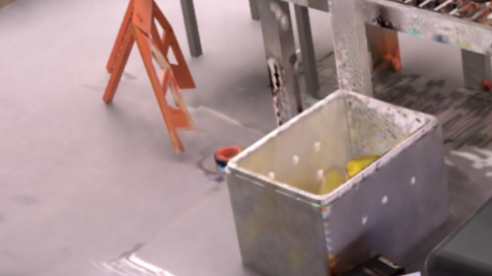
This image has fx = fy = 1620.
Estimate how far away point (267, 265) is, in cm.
434.5
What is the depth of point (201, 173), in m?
4.886
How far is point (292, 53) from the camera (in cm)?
485.5
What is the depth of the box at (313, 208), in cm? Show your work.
Physical span: about 63.8 cm
Opposite edges: (240, 255), (441, 127)
Span in pixels = sqrt((441 - 240)^2 + (255 - 127)^2) = 238 px
Distance = focal length * physical span / span in pixels = 1620 * 63.8 / 238 = 434.3 cm
